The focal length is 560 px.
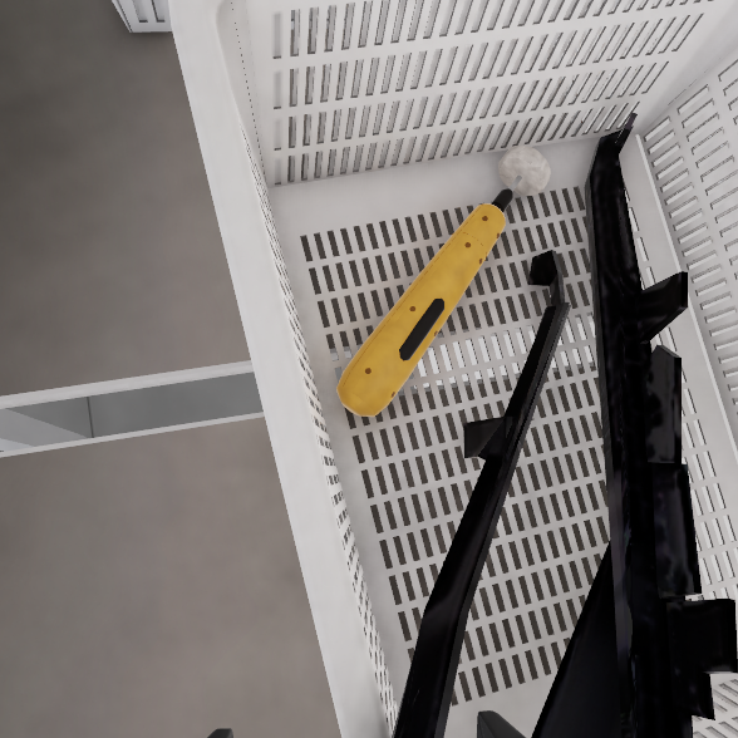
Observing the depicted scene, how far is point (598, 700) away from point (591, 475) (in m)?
0.126

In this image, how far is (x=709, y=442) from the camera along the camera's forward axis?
0.327 meters

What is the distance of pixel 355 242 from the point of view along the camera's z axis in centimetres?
31.6

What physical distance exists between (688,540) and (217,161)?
0.727 feet

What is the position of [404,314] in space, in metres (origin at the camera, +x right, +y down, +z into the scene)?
(0.016, -0.024, 0.285)

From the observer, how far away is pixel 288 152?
11.76 inches

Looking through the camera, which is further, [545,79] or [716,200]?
[716,200]

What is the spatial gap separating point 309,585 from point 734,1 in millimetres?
334

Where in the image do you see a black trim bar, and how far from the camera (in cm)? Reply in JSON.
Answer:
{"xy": [702, 634], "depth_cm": 19.4}

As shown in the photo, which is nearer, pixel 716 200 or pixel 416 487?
pixel 416 487

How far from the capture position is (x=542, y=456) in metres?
0.306

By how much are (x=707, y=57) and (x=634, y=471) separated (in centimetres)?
23.0

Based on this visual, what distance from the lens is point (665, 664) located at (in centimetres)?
20.4

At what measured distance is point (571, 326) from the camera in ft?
1.076

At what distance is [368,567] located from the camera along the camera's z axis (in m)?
0.275

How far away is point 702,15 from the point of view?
29.9 cm

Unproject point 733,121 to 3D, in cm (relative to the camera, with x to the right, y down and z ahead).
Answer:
(18.8, -12.5, 32.0)

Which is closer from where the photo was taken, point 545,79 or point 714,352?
point 545,79
